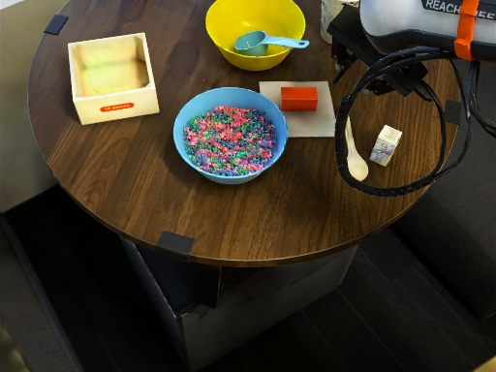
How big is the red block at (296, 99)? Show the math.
True size: about 6.2 cm
Edge pixels: (280, 99), (317, 99)
Apparent size = 317 - 280 = 37 px
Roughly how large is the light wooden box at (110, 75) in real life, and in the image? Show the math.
True size: about 14.5 cm
Edge pixels: (104, 37), (118, 118)
Apparent size = sqrt((118 - 104)^2 + (118 - 37)^2) = 82 px
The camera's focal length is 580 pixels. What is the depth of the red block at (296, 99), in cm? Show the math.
Depth = focal length * true size / apparent size = 580 * 6.2 / 37 = 97.2 cm
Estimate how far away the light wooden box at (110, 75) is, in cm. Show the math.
Depth = focal length * true size / apparent size = 580 * 14.5 / 82 = 102.6 cm
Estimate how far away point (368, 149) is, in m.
0.954
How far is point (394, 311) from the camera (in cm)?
189.1
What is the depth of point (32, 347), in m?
1.398
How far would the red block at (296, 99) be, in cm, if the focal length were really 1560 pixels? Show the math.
Depth = focal length * true size / apparent size = 1560 * 6.2 / 37 = 261.4 cm
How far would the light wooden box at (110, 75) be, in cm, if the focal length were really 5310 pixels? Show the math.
Depth = focal length * true size / apparent size = 5310 * 14.5 / 82 = 939.0 cm
